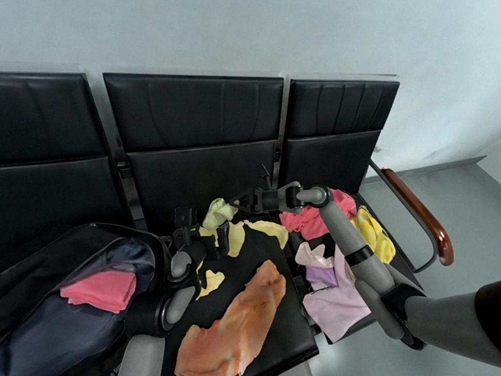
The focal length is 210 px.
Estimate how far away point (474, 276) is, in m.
1.418
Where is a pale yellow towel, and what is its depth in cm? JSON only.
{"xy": [263, 226], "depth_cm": 87.4}
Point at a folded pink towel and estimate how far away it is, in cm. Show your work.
Position in the image: (91, 290)
Edge pixels: (61, 287), (132, 293)
Size in pixels = √((132 − 61)² + (293 − 287)²) = 71 px
Actual size ≈ 20.9 cm
Distance from the camera = focal length × actual size / size in pixels = 210 × 20.9 / 71 = 61.8 cm
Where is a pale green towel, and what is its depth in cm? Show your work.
Position in the image: (214, 214)
Edge pixels: (209, 230), (226, 203)
Size in pixels = √((226 − 209)² + (230 − 203)²) = 32 px
Actual size ≈ 9.3 cm
Distance from the camera = focal length × actual size / size in pixels = 210 × 9.3 / 32 = 61.0 cm
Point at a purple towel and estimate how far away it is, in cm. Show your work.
Position in the image: (330, 275)
Edge pixels: (306, 275), (335, 277)
Size in pixels = √((335 − 306)² + (277 − 275)²) = 29 px
Actual size ≈ 11.0 cm
Distance from the camera = focal length × actual size / size in pixels = 210 × 11.0 / 29 = 79.7 cm
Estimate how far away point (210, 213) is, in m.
0.590
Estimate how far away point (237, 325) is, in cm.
63.6
